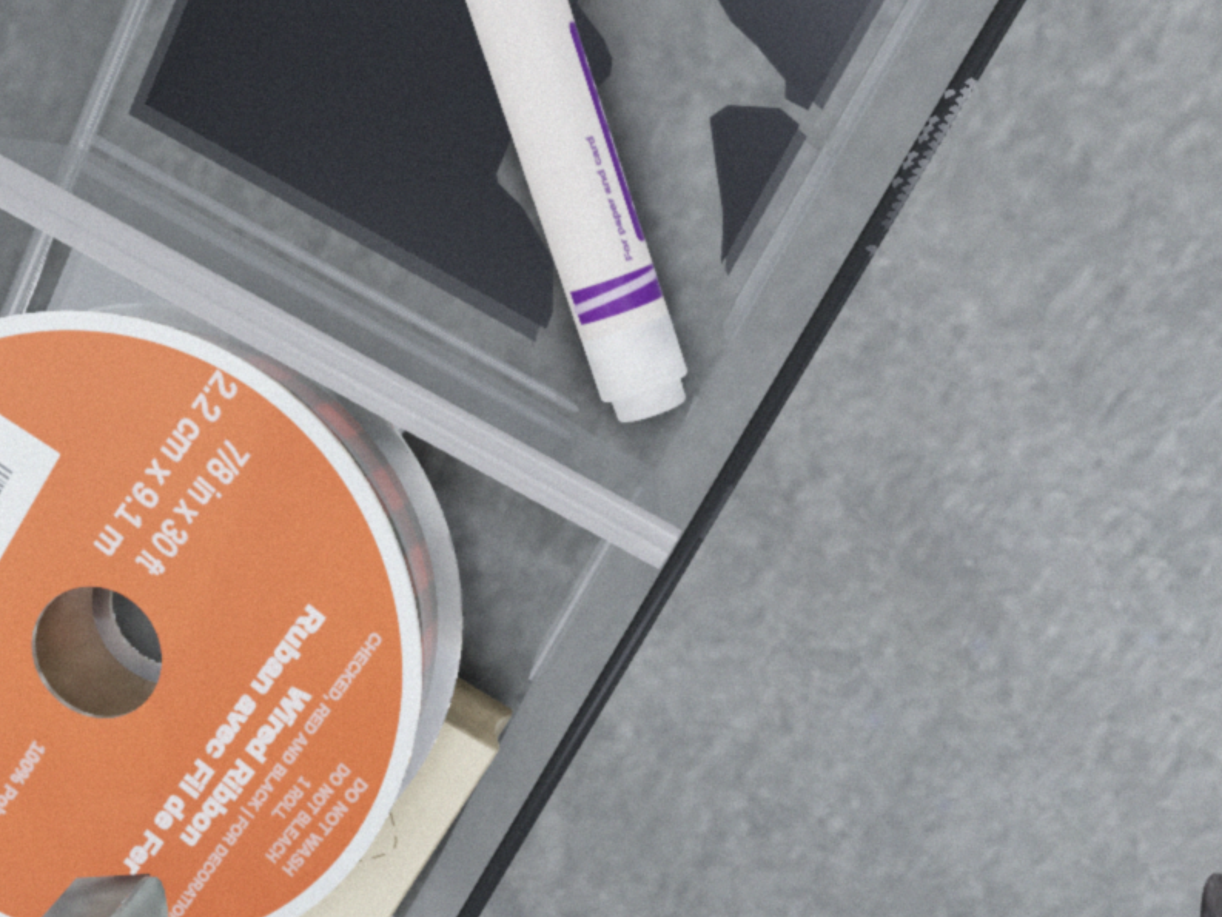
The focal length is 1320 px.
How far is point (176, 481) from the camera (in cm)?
18.8
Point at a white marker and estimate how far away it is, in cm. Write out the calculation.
Pixel: (587, 242)
Edges: (530, 191), (619, 161)
Size in pixels = √((619 − 530)² + (191 − 161)²) = 94 px
True size ≈ 1.5 cm
Distance = focal length × true size ÷ size in pixels = 1320 × 1.5 ÷ 94 = 21.1 cm
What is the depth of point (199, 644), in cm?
19.3
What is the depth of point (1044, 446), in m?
0.229
